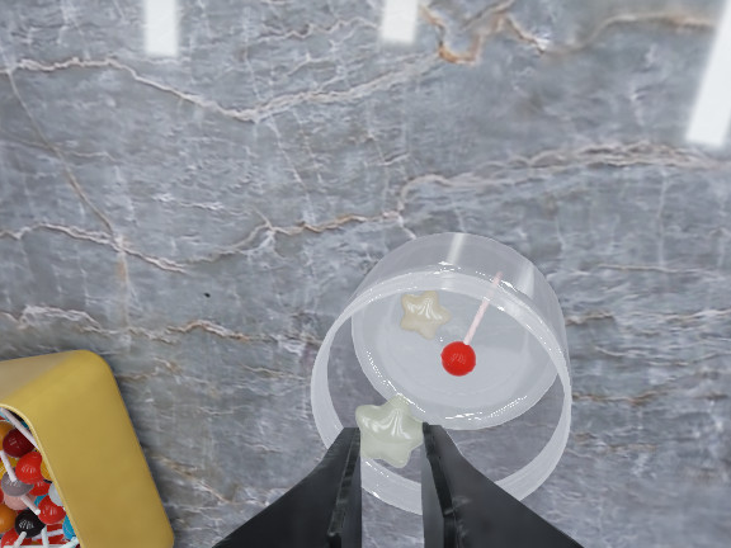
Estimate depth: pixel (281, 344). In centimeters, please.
I'd say 27.1 cm.
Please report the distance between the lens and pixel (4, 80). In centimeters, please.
Maybe 26.3 cm.
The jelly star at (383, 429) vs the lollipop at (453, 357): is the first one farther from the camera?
no
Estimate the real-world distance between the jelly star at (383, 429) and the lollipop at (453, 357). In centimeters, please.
It's about 8.0 cm.
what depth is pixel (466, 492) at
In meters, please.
Roughly 0.125 m.
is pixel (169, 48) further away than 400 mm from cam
no
